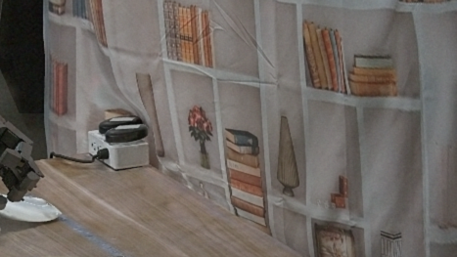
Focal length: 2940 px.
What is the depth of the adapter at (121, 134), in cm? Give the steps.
Real size ~ 8.5 cm
Endpoints: (104, 137), (147, 130)
Size in pixels = sqrt((147 - 104)**2 + (137 - 130)**2) = 44 px
Depth = focal length * real size / size in pixels = 2940 * 8.5 / 44 = 568.0 cm
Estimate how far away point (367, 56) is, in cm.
467.8
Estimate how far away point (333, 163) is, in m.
4.83
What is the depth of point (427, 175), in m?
4.59
